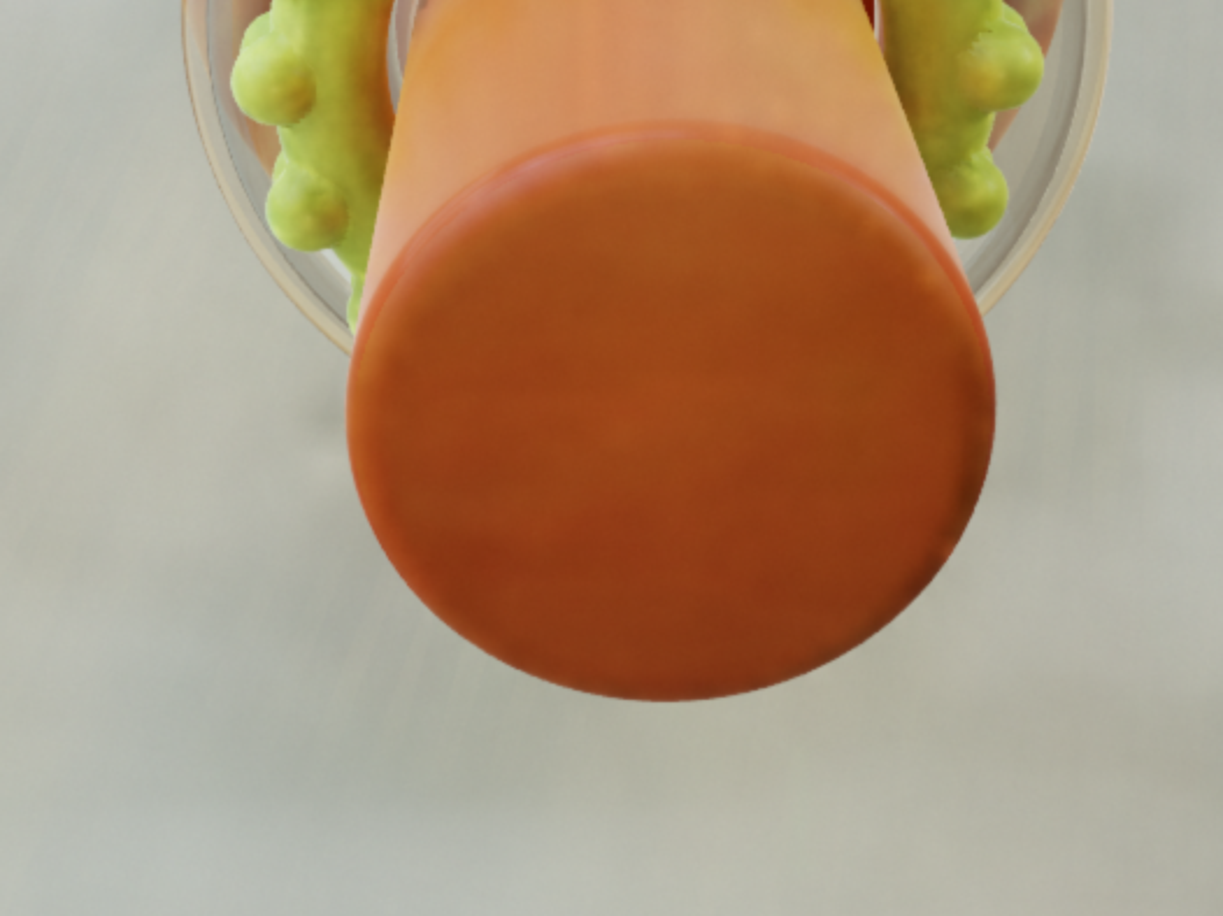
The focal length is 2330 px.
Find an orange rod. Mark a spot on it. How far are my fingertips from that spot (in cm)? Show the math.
Where the fingertips would meet: pixel (563, 299), depth ≈ 14.9 cm
Orange rod: pixel (666, 301), depth ≈ 13.4 cm
Ahead = object depth − fingertip depth = 13.4 − 14.9 = -1.5 cm
Right of the fingertips ≈ 0.6 cm
Down from the fingertips ≈ -0.1 cm
Straight-line distance = √(ahead² + right² + down²) = √((-1.5)² + 0.6² + (-0.1)²) = 1.6 cm
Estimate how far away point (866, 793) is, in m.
0.382
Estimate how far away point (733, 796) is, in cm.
38.3
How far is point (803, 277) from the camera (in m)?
0.134
